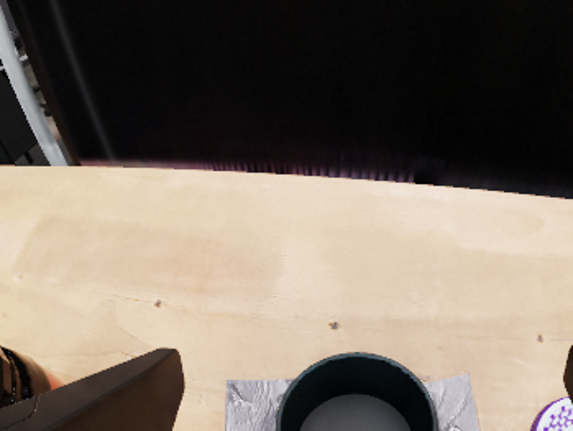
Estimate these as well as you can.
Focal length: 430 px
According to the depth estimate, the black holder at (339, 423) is 25 cm from the camera.
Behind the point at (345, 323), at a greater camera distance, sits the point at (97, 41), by 32 cm.
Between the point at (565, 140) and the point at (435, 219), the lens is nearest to the point at (435, 219).
